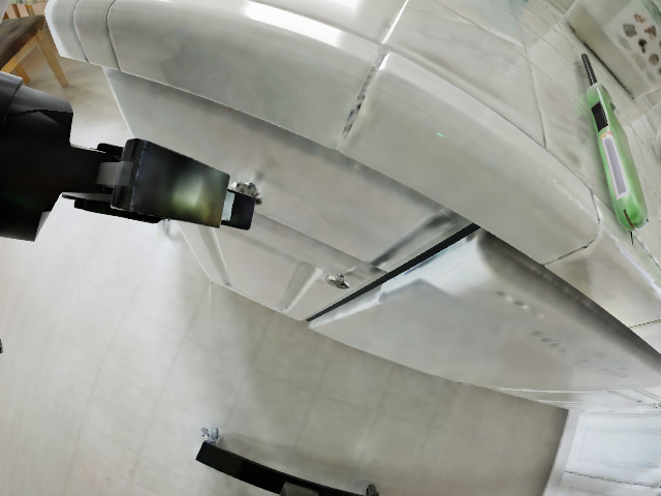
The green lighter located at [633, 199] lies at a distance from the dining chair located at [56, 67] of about 1856 mm.
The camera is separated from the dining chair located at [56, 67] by 869 mm.
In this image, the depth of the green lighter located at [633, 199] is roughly 135 mm.
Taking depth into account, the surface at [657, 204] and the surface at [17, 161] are 502 mm apart.
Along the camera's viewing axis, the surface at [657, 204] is 204 mm out.
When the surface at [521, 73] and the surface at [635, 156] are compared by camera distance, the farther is the surface at [635, 156].
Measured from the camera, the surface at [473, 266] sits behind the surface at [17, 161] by 148 mm.
